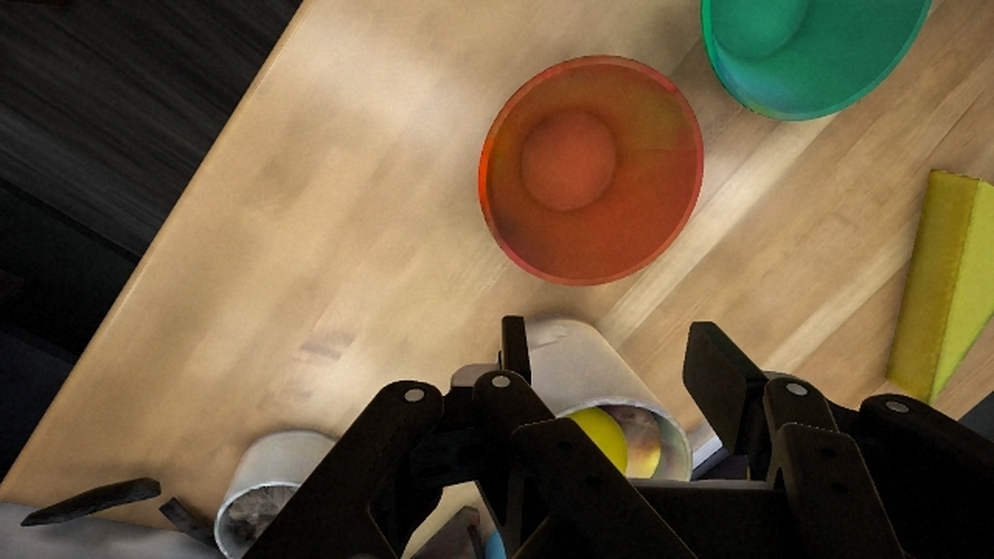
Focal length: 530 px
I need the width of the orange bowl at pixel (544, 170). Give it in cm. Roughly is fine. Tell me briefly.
My estimate is 12 cm.

